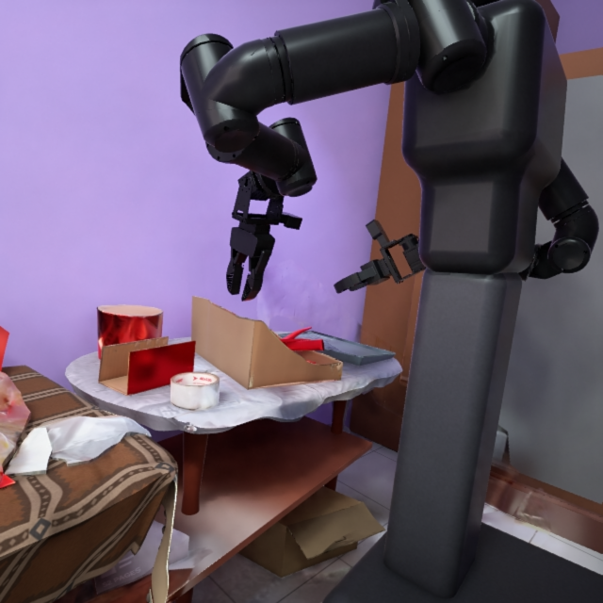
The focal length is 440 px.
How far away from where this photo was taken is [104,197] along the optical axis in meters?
1.06

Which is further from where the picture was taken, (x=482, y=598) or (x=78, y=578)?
(x=482, y=598)

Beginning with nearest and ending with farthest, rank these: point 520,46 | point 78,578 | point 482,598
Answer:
point 78,578 < point 520,46 < point 482,598

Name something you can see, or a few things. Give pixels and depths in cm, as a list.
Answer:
- wide tape roll (186,391): 74.9 cm
- crumpled white cloth (94,443): 60.5 cm
- white paper (39,452): 57.1 cm
- large cardboard box (231,334): 92.4 cm

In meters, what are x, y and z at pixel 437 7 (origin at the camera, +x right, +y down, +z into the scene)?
(0.168, -0.364, 0.543)

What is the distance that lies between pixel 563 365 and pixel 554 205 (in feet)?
2.25

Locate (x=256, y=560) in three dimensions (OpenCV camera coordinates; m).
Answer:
(-0.115, 0.667, 1.132)

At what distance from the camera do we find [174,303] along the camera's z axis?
4.100 ft

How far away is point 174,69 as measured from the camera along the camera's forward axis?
113.5cm

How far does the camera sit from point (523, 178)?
2.186 ft

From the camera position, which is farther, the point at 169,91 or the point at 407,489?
the point at 169,91

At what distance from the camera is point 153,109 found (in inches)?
43.77

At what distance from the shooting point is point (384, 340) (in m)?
1.84

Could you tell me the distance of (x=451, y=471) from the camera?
74.3 cm

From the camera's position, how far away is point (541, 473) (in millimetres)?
1425

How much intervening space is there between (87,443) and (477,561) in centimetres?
76.8

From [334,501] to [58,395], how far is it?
77.2cm

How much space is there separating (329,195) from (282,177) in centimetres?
89.7
